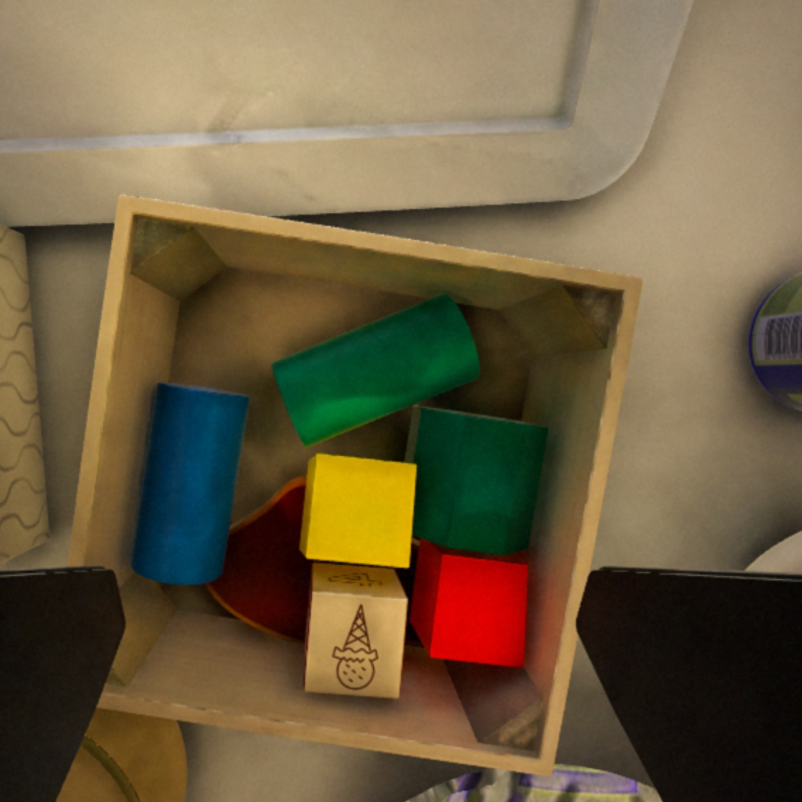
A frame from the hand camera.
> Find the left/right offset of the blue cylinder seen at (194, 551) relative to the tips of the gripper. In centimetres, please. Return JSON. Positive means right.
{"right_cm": -4.3}
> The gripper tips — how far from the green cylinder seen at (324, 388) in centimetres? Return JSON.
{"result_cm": 9.4}
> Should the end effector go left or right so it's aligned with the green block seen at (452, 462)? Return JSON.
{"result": "right"}
